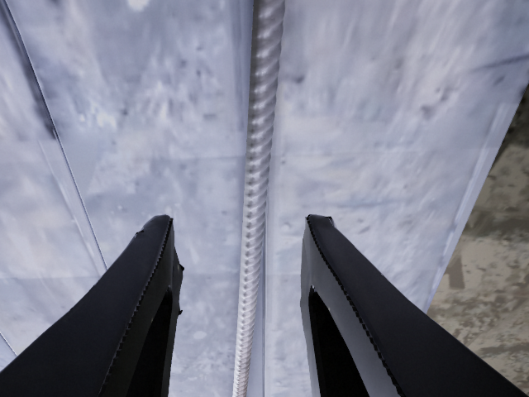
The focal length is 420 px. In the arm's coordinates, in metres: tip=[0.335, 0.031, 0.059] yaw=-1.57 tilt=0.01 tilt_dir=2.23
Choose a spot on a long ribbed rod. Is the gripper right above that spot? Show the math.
Long ribbed rod: at (254, 179)
Where the gripper would land: (235, 35)
Offset right in the image ≈ 0.010 m
Offset up in the image ≈ -0.068 m
Image right, in the arm's axes = (cos(yaw), sin(yaw)) = (cos(-1.57), sin(-1.57)) = (0.001, -1.000)
Image up, in the arm's axes = (-sin(yaw), cos(yaw)) = (1.000, 0.001)
Move = offset right × image right + offset up × image up = 0.010 × (0.001, -1.000) + (-0.068) × (1.000, 0.001) = (-0.068, -0.010) m
Target = tip + move = (0.335, 0.031) + (-0.068, -0.010) = (0.267, 0.021) m
Length of the move = √((-0.068)² + (-0.010)²) = 0.069 m
Lined up (within 0.02 m)? 0.069 ≥ 0.02, so no
